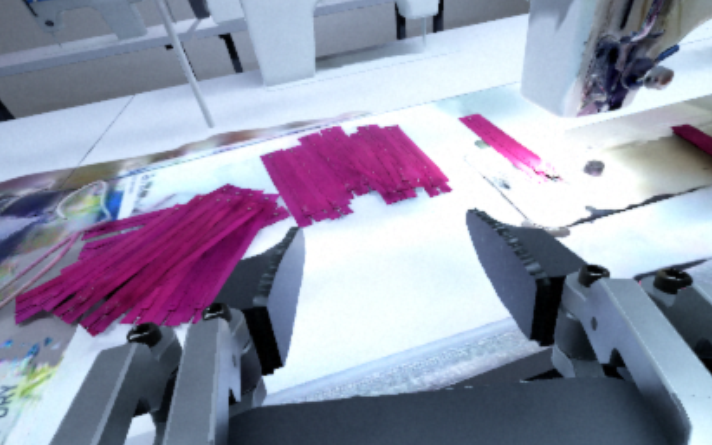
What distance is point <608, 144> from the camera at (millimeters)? About 462mm from the camera.
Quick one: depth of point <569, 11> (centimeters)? It's roughly 31.4cm from the lens.
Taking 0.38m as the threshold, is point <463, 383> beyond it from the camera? no
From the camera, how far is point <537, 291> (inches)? 3.0in, roughly.
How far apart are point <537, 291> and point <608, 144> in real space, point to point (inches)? That's roughly 19.8in.
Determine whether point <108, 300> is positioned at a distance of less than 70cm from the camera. yes
